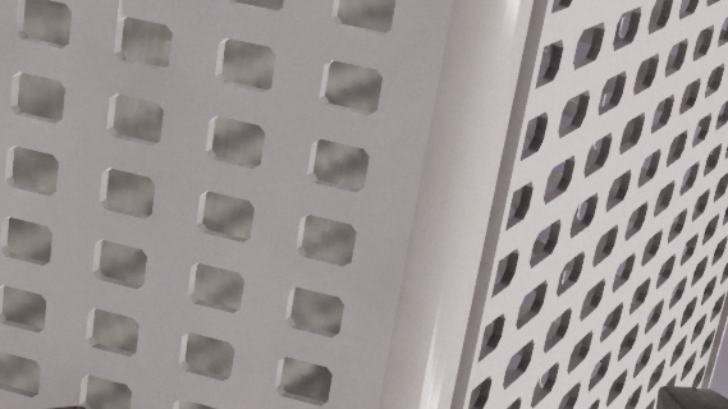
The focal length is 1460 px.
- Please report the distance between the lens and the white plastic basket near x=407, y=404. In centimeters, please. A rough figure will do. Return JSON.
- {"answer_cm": 20}
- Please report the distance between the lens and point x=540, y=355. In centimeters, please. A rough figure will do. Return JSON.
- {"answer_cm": 24}
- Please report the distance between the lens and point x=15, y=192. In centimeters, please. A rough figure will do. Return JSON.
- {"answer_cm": 20}
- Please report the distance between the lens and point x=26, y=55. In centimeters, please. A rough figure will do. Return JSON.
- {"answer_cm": 19}
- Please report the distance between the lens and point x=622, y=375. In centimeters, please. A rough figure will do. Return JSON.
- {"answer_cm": 30}
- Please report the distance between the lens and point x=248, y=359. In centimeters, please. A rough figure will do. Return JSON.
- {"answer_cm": 20}
